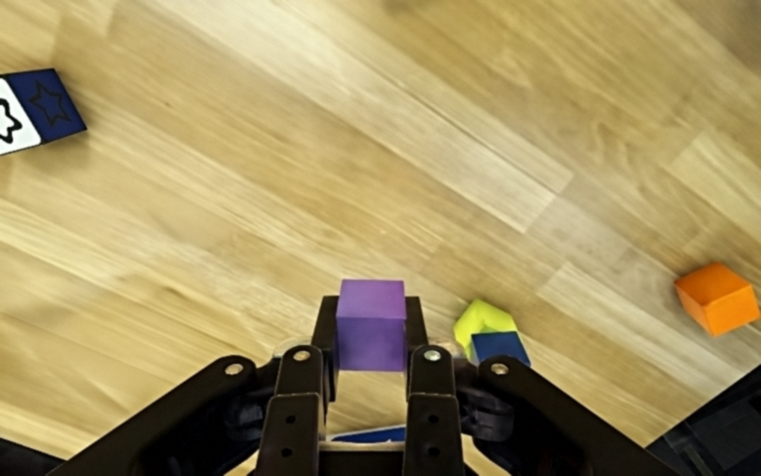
Where is the orange cube at pixel <700, 289> left-right relative to the gripper fingers, and how far? (Unit: cm)
Answer: right by 18.1 centimetres
how far in front of the tool tip is the orange cube at pixel <700, 289>, along the approach
(Unit: cm)
Answer: ~6.1 centimetres
